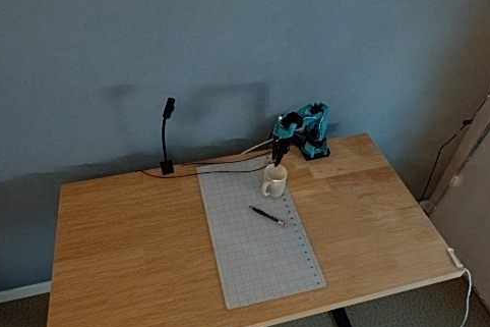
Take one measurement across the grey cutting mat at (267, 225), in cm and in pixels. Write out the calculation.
Actual size ≈ 30.3 cm
Edge pixels: (211, 238), (299, 219)
Size in the image = √((299 − 211)² + (238 − 219)²) = 90 px
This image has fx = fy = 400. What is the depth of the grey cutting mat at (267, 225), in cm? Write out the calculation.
Depth = focal length × actual size ÷ size in the image = 400 × 30.3 ÷ 90 = 134.7 cm
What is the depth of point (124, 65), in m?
1.31
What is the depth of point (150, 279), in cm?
117.2
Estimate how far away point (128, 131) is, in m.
1.50
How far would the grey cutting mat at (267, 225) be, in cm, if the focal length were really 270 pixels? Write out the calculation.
Depth = focal length × actual size ÷ size in the image = 270 × 30.3 ÷ 90 = 90.9 cm
